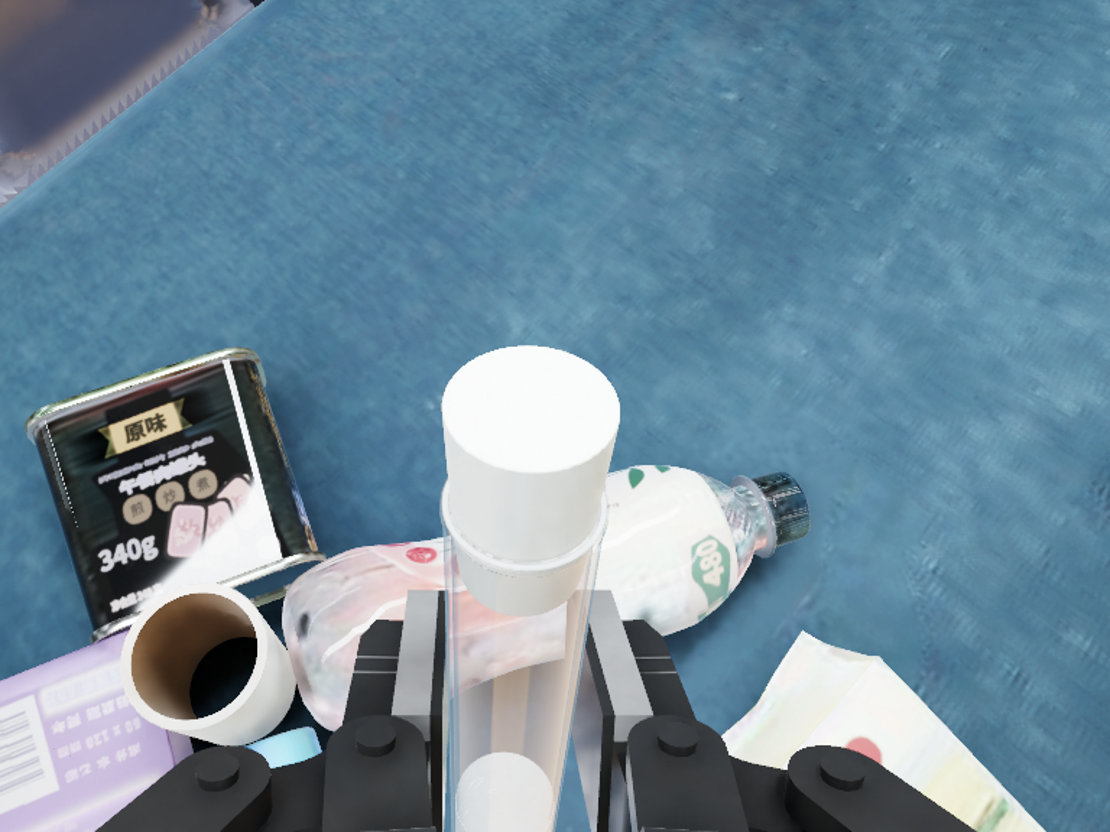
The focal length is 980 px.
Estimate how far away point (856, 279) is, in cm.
49.0
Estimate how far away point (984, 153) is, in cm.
52.3
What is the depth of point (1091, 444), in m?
0.465
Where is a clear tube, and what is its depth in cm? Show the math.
Position in the image: (521, 724)
Endpoints: (446, 655), (583, 655)
Apparent size = 583 - 446 = 137 px
Real size ≈ 1.9 cm
Depth = focal length · real size / apparent size = 980 · 1.9 / 137 = 13.6 cm
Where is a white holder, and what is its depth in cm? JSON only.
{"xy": [217, 616], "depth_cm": 35.9}
